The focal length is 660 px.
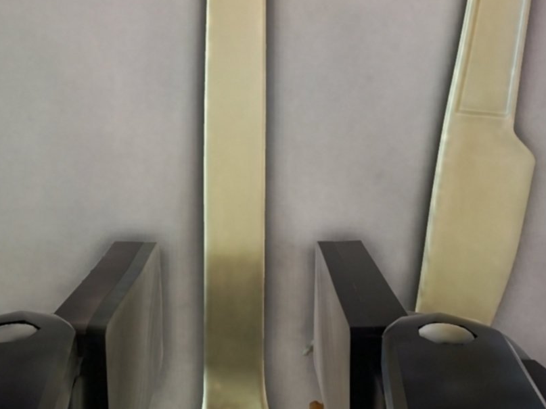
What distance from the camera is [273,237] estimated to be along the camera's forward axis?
11.8 centimetres

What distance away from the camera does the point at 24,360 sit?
5.5 cm

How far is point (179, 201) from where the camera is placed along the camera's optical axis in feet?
0.379

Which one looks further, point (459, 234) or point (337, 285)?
point (459, 234)

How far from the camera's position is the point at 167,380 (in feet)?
0.405

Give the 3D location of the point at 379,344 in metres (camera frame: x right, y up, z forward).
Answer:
(0.011, -0.015, 0.069)

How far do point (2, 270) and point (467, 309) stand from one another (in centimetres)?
8.4

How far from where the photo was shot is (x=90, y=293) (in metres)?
0.078

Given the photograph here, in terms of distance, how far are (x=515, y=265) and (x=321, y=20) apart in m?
0.056

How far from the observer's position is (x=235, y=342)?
10.9 cm

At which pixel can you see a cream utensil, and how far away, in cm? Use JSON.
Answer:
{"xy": [503, 165], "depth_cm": 11.3}

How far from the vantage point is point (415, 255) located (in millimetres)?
119

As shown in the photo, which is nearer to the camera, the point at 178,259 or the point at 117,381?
the point at 117,381

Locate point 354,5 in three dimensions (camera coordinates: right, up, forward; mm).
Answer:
(13, 33, 109)

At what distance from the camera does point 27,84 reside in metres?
0.110

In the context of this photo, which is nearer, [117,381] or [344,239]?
[117,381]
